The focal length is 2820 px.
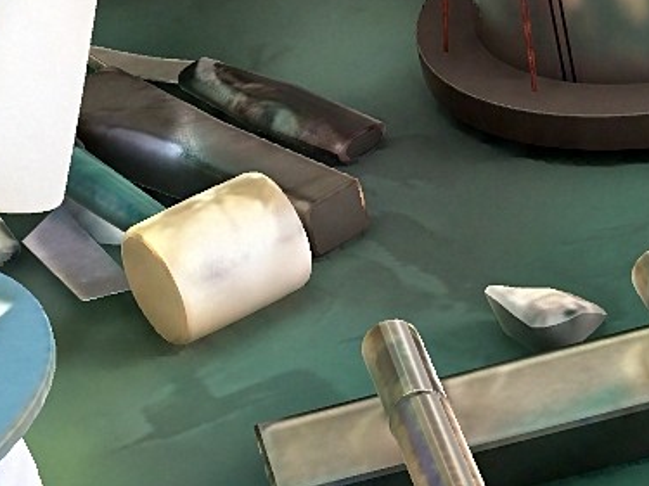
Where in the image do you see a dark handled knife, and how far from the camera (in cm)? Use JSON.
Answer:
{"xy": [312, 123], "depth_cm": 113.2}

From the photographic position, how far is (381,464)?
89.8cm

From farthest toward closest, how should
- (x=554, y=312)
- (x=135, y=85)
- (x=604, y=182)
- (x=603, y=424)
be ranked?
(x=135, y=85), (x=604, y=182), (x=554, y=312), (x=603, y=424)

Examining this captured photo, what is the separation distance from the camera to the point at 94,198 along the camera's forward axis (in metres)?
1.091

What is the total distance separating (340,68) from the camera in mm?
1192

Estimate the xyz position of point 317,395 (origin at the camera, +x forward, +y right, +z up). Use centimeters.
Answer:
(98.1, -0.2, -5.3)

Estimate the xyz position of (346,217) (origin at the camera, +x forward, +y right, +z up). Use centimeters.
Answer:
(106.0, 0.8, 1.0)

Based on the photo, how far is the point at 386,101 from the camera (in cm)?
115.8

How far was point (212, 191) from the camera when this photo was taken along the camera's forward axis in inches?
40.40

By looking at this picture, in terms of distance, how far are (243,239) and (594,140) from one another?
0.149 meters

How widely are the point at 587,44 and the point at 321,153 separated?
11.9cm

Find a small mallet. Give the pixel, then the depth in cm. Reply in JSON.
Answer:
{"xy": [213, 232], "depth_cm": 100.8}

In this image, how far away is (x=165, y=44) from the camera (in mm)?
1249

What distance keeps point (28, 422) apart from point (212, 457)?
0.211 m

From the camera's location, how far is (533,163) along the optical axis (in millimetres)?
1088

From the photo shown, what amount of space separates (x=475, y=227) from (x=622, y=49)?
0.293 ft

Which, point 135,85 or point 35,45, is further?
point 135,85

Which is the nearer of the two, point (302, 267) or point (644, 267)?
point (644, 267)

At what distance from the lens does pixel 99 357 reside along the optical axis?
3.387 feet
